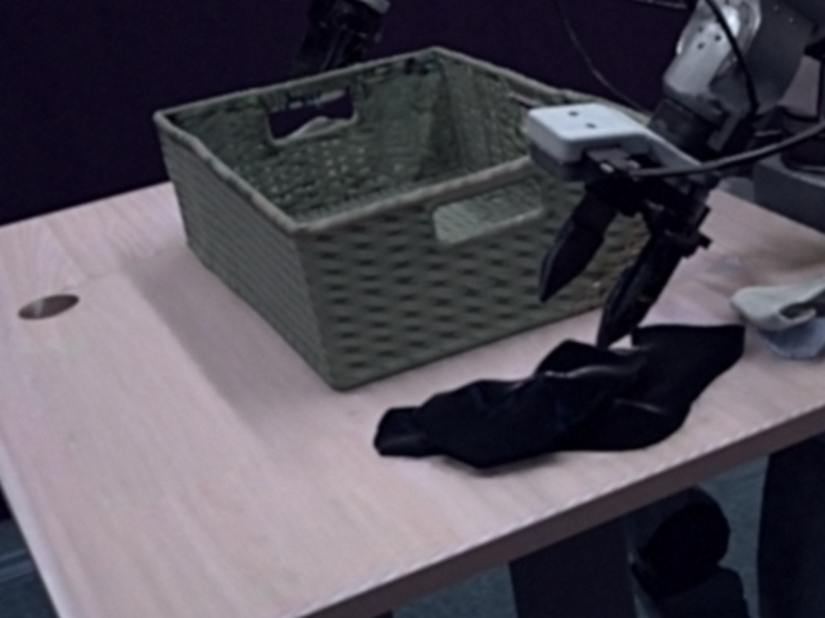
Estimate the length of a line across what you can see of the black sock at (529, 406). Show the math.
Actual span ≈ 14.3 cm
Endpoints: (431, 447), (645, 359)
Span in the image = √((645 - 431)² + (447 - 359)²) = 231 px
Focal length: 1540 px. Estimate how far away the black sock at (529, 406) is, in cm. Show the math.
Depth = focal length · actual span / span in the image = 1540 · 14.3 / 231 = 95.3 cm
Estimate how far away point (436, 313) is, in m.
1.021
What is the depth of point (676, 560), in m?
1.473
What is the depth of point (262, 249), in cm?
106.5
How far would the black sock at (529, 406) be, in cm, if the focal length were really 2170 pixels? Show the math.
Depth = focal length · actual span / span in the image = 2170 · 14.3 / 231 = 134.3 cm
